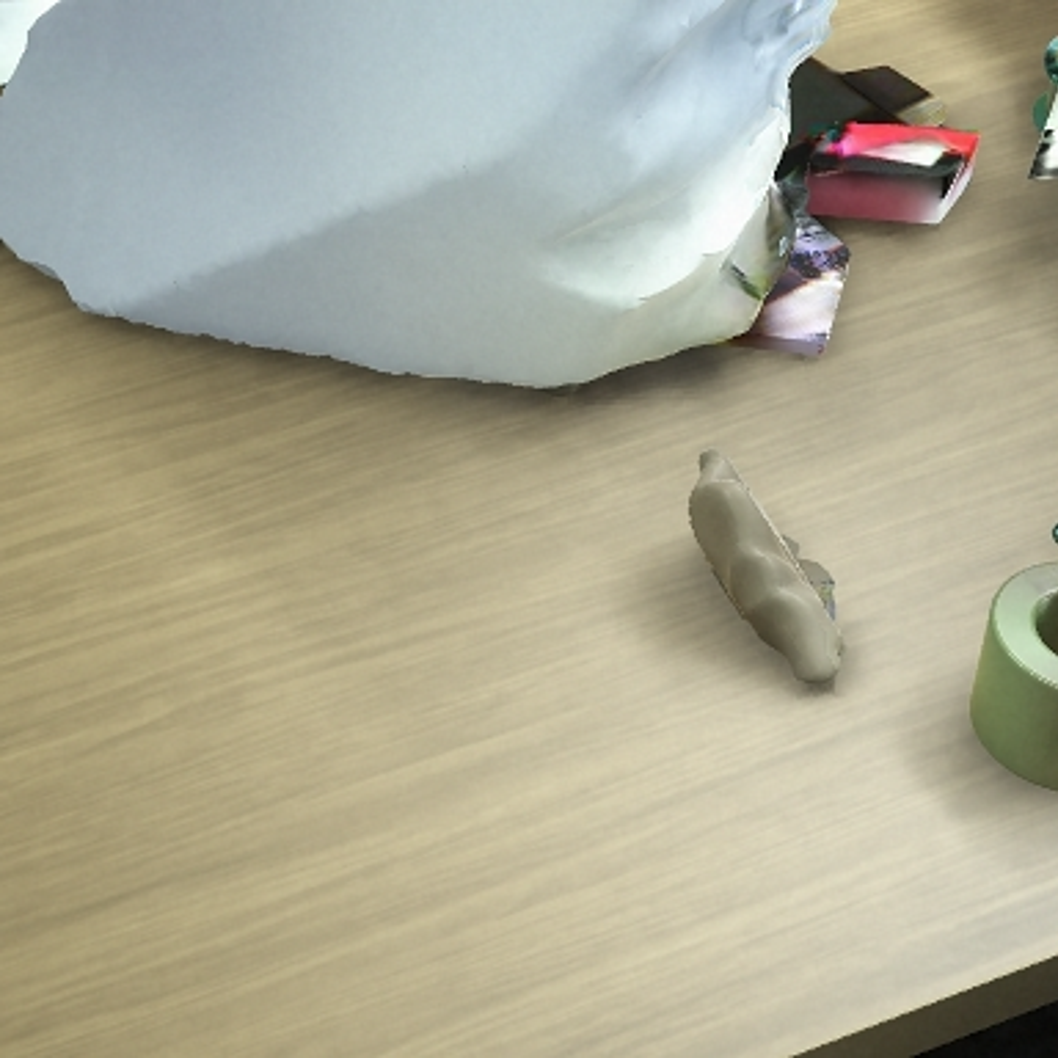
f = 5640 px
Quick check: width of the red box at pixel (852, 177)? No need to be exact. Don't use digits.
four centimetres

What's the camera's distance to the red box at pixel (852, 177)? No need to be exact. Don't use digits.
two hundred forty-three centimetres

